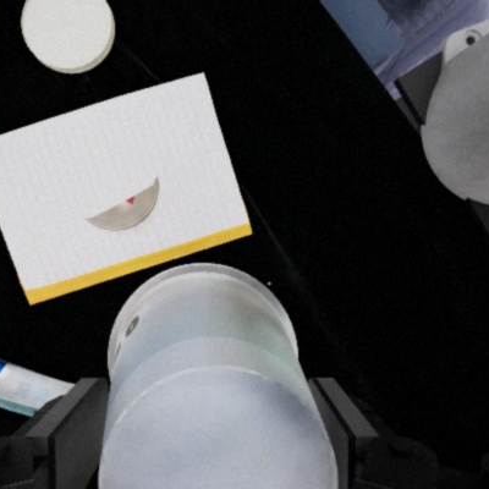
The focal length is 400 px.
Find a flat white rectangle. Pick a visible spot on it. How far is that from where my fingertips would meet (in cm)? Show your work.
Where the fingertips would meet: at (207, 412), depth ≈ 11.9 cm
Flat white rectangle: at (94, 177), depth ≈ 34.3 cm
Ahead = object depth − fingertip depth = 34.3 − 11.9 = 22.4 cm
Right of the fingertips ≈ -10.5 cm
Down from the fingertips ≈ -10.7 cm
Distance = √(ahead² + right² + down²) = √(22.4² + (-10.5)² + (-10.7)²) = 27.0 cm
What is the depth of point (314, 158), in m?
0.360
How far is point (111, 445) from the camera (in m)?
0.092
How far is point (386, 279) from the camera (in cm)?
36.4
